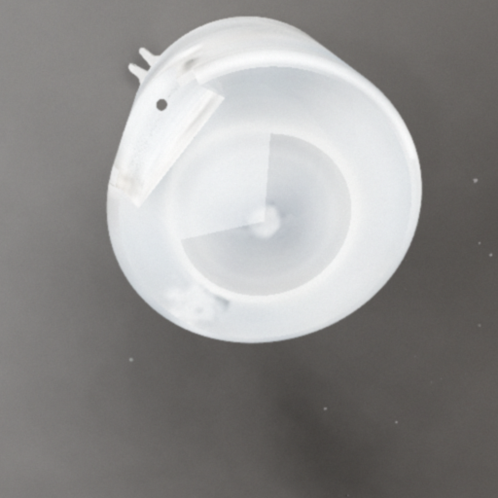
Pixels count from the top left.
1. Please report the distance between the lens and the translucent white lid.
0.099 metres
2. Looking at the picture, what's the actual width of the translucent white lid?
0.059 metres
